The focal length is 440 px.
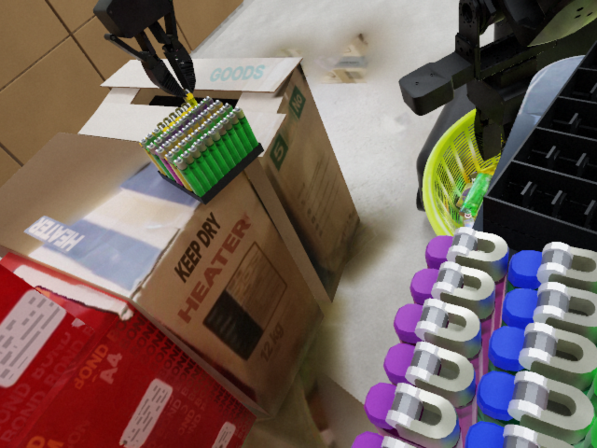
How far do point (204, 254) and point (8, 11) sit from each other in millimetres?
1492

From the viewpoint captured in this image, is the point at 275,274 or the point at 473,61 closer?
the point at 473,61

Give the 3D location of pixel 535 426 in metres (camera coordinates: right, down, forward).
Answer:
(0.051, 0.044, 0.095)

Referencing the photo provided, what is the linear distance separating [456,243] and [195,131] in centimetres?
52.7

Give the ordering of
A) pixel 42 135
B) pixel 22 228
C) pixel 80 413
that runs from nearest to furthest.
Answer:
pixel 80 413 → pixel 22 228 → pixel 42 135

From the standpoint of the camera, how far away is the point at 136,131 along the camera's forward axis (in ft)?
2.817

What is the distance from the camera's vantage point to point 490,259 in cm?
11.8

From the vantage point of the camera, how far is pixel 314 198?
3.068 feet

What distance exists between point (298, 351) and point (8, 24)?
61.08 inches

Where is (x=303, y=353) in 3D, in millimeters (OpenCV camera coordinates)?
(12, 294, 992)

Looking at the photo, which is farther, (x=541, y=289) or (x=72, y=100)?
(x=72, y=100)

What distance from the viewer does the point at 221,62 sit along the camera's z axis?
90.4 cm

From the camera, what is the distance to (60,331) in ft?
1.685

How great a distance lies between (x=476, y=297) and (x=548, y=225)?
0.279ft

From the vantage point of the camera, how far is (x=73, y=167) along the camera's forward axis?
798 millimetres

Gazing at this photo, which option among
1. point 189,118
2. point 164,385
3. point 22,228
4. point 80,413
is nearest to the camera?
point 80,413

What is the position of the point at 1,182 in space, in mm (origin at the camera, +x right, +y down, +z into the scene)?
(-1127, -157, 1647)

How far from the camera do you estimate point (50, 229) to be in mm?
700

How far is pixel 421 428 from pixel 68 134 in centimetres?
95.5

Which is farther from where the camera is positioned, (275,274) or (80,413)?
(275,274)

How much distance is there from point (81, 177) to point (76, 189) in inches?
1.19

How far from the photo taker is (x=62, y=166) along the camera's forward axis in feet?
2.665

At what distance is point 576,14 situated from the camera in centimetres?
36.3
